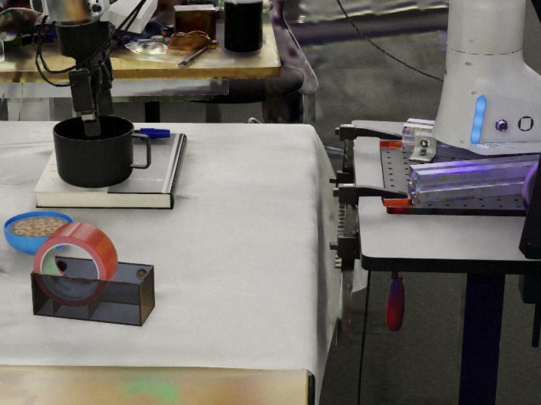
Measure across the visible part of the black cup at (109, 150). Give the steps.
Real span ≈ 14.7 cm
Edges: (55, 154), (151, 148)
Span in pixels = sqrt((151 - 55)^2 + (154 - 148)^2) = 96 px
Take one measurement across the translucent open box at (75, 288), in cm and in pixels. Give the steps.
Real span ≈ 15.8 cm
Edges: (31, 284), (154, 296)
Span in pixels = sqrt((154 - 31)^2 + (296 - 284)^2) = 124 px
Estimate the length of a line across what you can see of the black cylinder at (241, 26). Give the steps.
Real span ≈ 7.4 cm
Edges: (224, 26), (262, 26)
Span in pixels = 262 - 224 = 38 px
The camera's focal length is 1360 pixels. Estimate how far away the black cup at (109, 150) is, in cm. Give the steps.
Distance from the camera = focal length * real span / span in pixels = 1360 * 14.7 / 96 = 208.2 cm
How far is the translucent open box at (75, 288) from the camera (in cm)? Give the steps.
Distance from the camera = focal length * real span / span in pixels = 1360 * 15.8 / 124 = 173.3 cm
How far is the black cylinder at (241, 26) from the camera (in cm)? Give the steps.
Distance from the camera = focal length * real span / span in pixels = 1360 * 7.4 / 38 = 264.8 cm
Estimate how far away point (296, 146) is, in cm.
232.9
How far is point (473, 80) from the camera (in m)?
2.00
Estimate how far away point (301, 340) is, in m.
1.67
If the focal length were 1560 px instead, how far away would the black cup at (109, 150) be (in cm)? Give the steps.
Distance from the camera = focal length * real span / span in pixels = 1560 * 14.7 / 96 = 238.9 cm
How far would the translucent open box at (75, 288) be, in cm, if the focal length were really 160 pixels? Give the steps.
Distance from the camera = focal length * real span / span in pixels = 160 * 15.8 / 124 = 20.4 cm
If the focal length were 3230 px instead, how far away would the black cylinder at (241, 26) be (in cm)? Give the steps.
Distance from the camera = focal length * real span / span in pixels = 3230 * 7.4 / 38 = 629.0 cm
